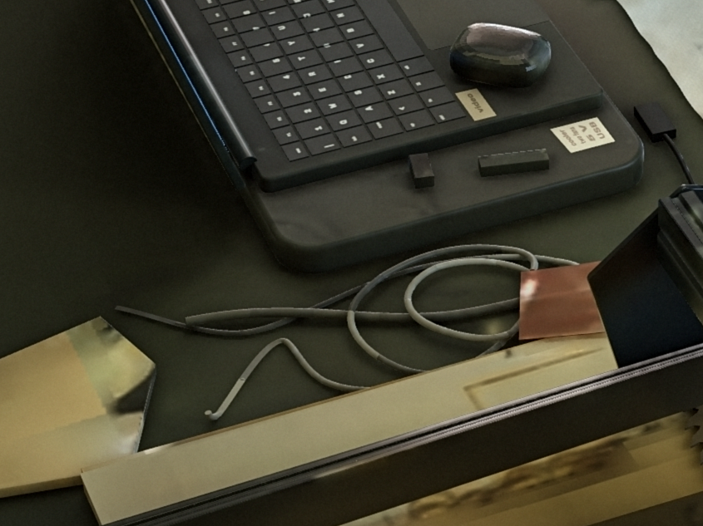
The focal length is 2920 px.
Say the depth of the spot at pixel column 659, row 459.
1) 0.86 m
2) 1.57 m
2

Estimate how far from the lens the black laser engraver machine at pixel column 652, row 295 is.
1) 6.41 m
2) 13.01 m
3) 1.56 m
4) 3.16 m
3

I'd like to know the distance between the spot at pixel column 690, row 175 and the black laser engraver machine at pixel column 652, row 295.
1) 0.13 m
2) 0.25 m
2

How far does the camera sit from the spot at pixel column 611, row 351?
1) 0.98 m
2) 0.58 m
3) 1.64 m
3

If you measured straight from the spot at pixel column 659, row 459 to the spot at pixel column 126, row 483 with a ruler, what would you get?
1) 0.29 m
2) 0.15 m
1

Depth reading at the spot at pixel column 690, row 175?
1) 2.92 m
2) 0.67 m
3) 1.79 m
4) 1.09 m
3

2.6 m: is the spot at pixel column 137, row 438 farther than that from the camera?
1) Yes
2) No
2

